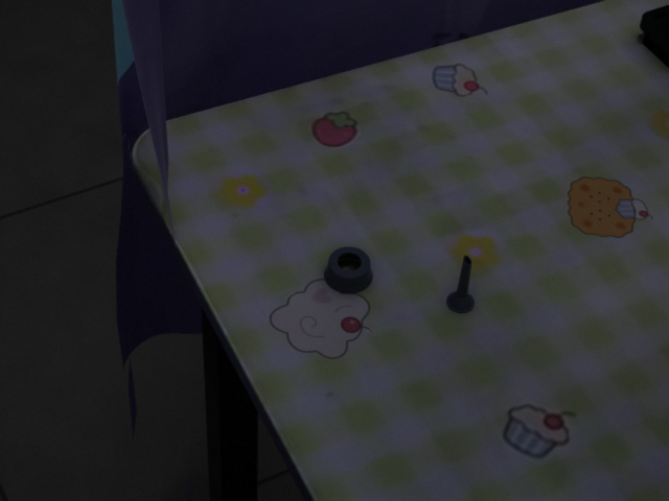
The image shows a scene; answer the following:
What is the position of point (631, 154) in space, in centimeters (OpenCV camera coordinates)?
(24.2, -7.8, 108.2)

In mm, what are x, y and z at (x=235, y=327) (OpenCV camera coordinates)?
(-70, 54, 941)

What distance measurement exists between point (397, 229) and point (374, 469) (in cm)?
21.8

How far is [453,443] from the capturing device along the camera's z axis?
0.882m

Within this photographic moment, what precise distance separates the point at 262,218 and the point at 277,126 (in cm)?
10.5

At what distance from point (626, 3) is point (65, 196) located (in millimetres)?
1088

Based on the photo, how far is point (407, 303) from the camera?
3.159 ft

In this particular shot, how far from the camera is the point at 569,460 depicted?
0.876 m

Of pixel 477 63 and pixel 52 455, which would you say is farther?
pixel 52 455

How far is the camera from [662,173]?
106.8 centimetres

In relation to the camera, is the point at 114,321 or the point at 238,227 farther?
the point at 114,321

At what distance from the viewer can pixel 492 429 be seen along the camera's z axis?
89.1 centimetres

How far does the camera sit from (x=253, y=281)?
97.1cm

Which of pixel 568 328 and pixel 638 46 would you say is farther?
pixel 638 46

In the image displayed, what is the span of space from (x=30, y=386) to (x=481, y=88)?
923 millimetres

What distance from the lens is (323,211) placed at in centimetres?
102.2

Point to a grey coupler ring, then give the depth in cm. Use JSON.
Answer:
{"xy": [333, 275], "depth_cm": 96.2}

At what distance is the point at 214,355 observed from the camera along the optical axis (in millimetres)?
1206
